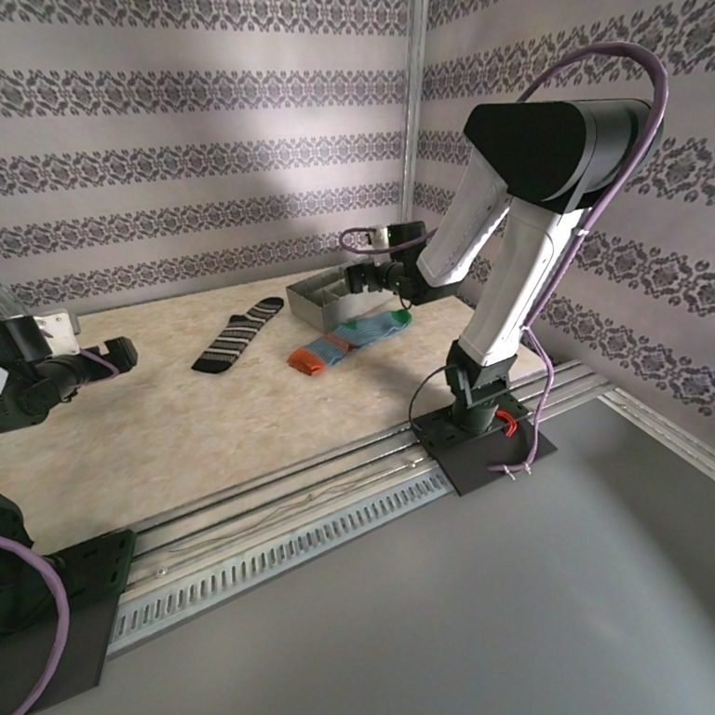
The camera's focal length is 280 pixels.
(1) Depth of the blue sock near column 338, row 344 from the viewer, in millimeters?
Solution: 649
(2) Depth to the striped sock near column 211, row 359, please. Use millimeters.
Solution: 629
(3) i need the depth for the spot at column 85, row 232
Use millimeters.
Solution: 744
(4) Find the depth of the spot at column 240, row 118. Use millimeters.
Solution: 729
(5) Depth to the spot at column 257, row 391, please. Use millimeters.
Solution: 563
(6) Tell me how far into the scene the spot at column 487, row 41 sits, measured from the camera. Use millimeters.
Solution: 594
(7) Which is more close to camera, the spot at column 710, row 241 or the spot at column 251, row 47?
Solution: spot at column 710, row 241
